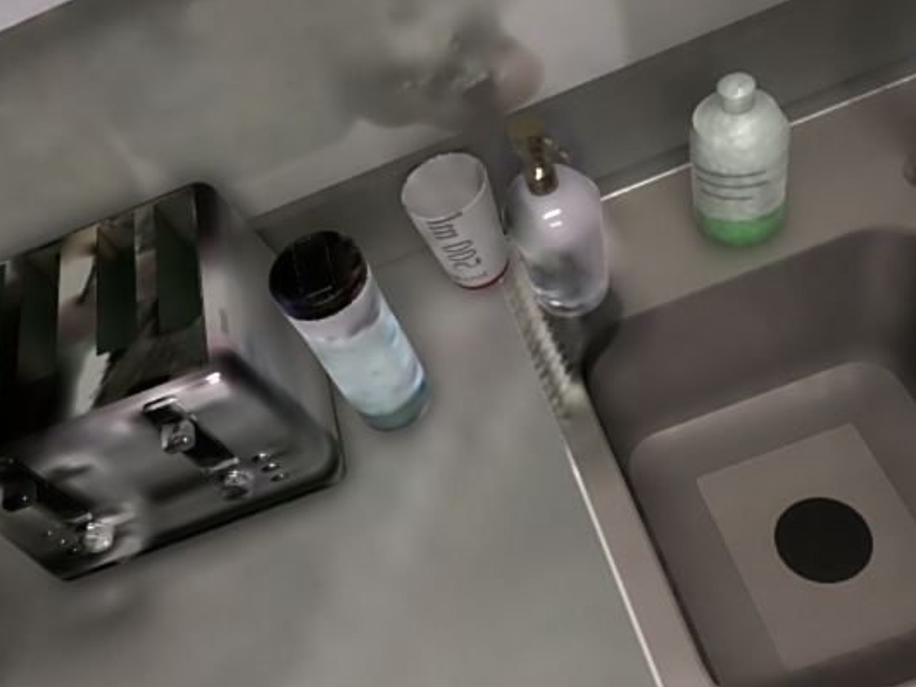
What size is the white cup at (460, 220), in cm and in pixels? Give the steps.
True size ≈ 12.4 cm
Edge pixels: (430, 159), (493, 284)
Size in pixels = √((493 - 430)² + (284 - 159)²) = 140 px
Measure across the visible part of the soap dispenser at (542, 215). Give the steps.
True size ≈ 7.6 cm
Edge pixels: (502, 219), (601, 210)
Size in pixels = √((601 - 502)² + (219 - 210)²) = 99 px
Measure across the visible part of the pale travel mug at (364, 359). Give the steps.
True size ≈ 6.6 cm
Edge pixels: (332, 379), (405, 335)
Size in pixels = √((405 - 332)² + (379 - 335)²) = 85 px
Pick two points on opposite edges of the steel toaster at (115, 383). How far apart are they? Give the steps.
True size ≈ 27.1 cm
Edge pixels: (56, 236), (179, 543)
Size in pixels = √((179 - 56)² + (543 - 236)²) = 331 px
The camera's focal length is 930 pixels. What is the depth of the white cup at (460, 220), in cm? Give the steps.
Distance from the camera = focal length × true size / size in pixels = 930 × 12.4 / 140 = 82.4 cm
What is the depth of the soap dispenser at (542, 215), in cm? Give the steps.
Distance from the camera = focal length × true size / size in pixels = 930 × 7.6 / 99 = 71.4 cm
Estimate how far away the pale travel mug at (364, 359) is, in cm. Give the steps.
Distance from the camera = focal length × true size / size in pixels = 930 × 6.6 / 85 = 72.2 cm
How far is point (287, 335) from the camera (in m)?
0.765
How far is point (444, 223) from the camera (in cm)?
75.2
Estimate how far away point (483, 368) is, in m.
0.790
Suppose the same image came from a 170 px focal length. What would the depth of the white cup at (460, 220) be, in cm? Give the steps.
Distance from the camera = focal length × true size / size in pixels = 170 × 12.4 / 140 = 15.1 cm
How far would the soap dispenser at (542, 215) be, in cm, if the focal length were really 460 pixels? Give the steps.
Distance from the camera = focal length × true size / size in pixels = 460 × 7.6 / 99 = 35.3 cm
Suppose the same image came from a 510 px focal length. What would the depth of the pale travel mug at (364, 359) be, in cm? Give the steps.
Distance from the camera = focal length × true size / size in pixels = 510 × 6.6 / 85 = 39.6 cm
